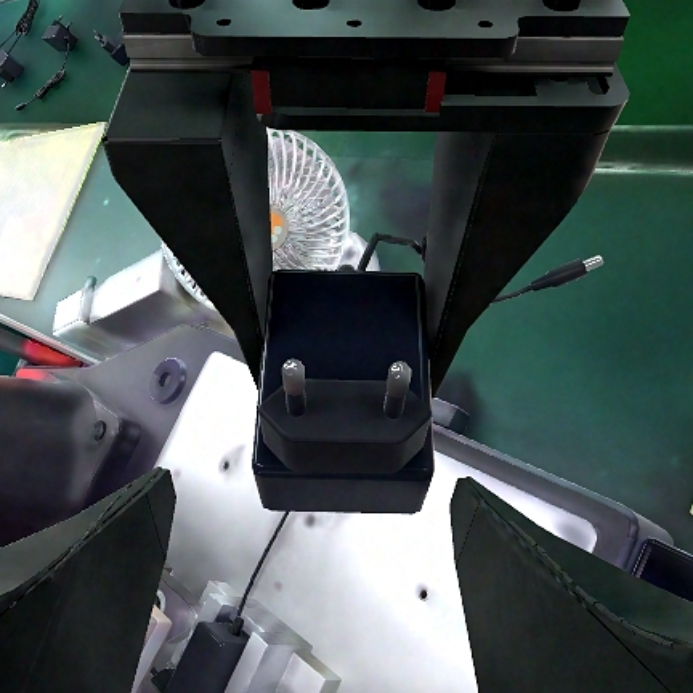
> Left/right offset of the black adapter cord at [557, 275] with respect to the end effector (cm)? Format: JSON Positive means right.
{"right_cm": 10.4}
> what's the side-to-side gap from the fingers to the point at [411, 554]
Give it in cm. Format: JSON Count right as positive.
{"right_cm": 4.8}
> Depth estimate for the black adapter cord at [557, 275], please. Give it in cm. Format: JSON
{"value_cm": 31.6}
